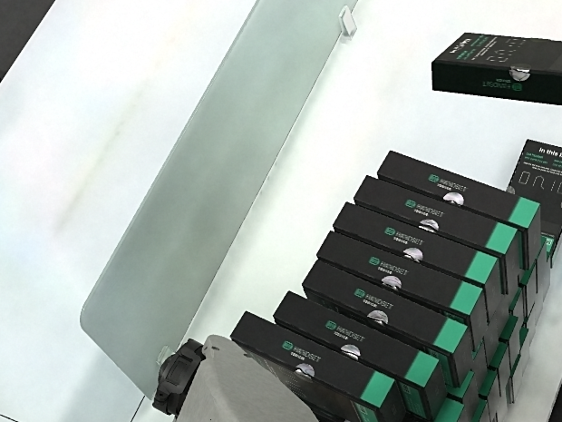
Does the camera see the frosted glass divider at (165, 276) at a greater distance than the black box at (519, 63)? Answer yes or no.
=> Yes.
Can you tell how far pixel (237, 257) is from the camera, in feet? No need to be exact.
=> 6 ft.
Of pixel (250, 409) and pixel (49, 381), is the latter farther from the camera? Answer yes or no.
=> Yes.
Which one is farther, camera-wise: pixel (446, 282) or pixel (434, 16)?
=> Pixel (434, 16).
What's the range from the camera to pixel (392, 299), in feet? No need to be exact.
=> 4 ft.
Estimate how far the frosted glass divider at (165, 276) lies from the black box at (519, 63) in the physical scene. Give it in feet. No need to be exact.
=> 2 ft.
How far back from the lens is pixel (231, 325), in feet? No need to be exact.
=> 6 ft.
